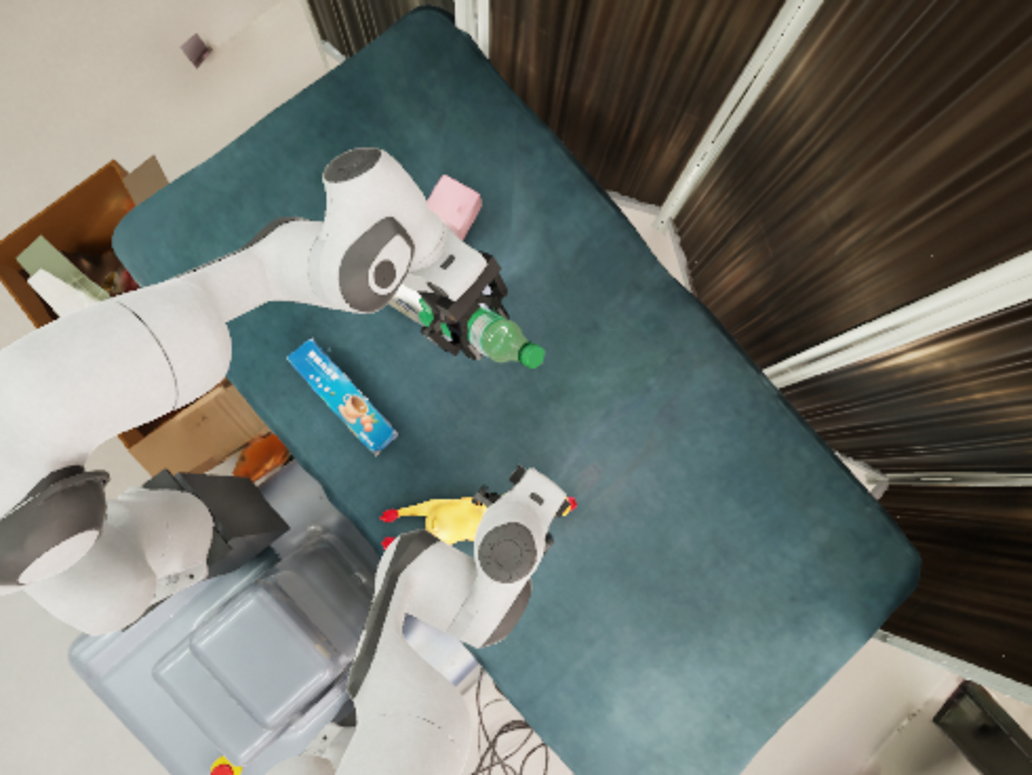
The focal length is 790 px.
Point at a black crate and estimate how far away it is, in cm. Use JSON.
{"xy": [997, 729], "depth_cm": 222.9}
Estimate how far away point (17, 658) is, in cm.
188.8
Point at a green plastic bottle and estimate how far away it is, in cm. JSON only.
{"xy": [489, 331], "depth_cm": 108.3}
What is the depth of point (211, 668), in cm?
124.5
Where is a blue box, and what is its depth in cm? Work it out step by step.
Pixel: (365, 432)
Edges: (299, 349), (387, 446)
Size in the image = √((387 - 299)² + (446 - 349)²) = 131 px
True size ≈ 21.4 cm
Distance = focal length × true size / size in the image = 790 × 21.4 / 131 = 129.1 cm
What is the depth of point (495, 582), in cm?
91.7
